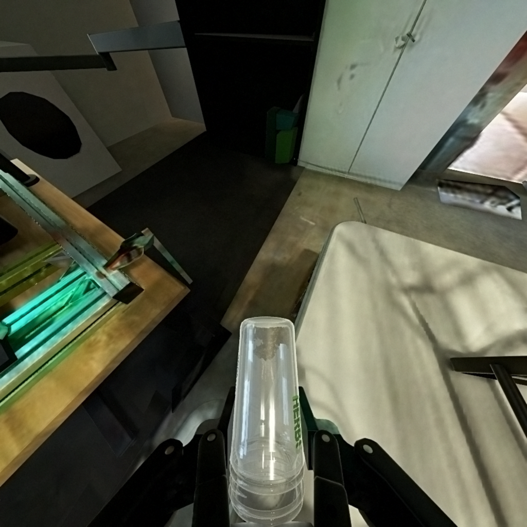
(1) In the wrist camera image, what side-to-side and up-down translation aligns the tool tip with the black wire rack at (511, 369)?
Solution: right by 0.210 metres, then up by 0.018 metres
(2) Along the gripper's pointing direction, how far is the fingertip plane from the black wire rack at (511, 369)?
Solution: 0.007 metres
